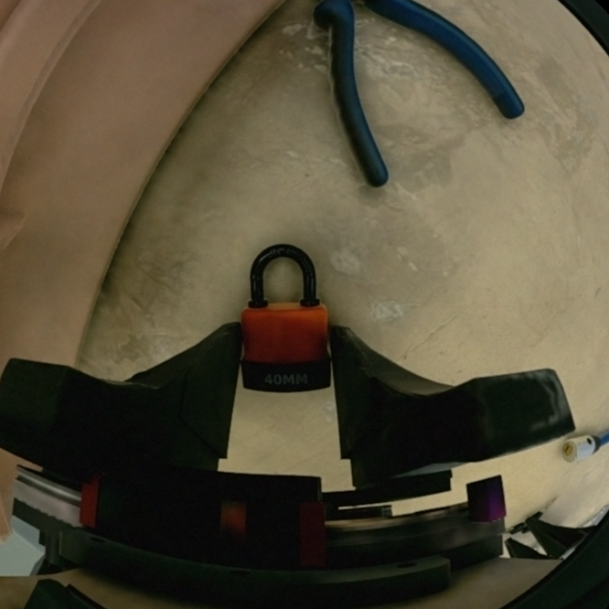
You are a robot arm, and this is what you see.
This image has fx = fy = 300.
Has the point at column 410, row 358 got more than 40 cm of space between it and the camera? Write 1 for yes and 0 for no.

0

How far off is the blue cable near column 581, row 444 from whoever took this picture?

18.3 cm.

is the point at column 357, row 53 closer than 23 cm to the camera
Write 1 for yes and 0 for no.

1

